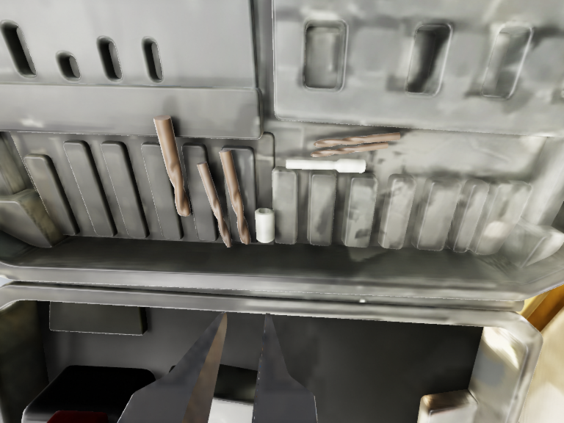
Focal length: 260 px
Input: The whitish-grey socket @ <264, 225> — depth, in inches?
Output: 5.0 inches.
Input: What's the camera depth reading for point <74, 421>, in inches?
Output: 5.4 inches.
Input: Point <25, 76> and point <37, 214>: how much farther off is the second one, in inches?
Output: 0.9 inches.
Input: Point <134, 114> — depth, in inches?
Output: 4.3 inches.
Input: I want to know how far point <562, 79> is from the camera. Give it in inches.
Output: 4.0 inches.
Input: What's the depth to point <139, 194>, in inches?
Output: 5.3 inches.
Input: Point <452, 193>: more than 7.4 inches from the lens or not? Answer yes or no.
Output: No.
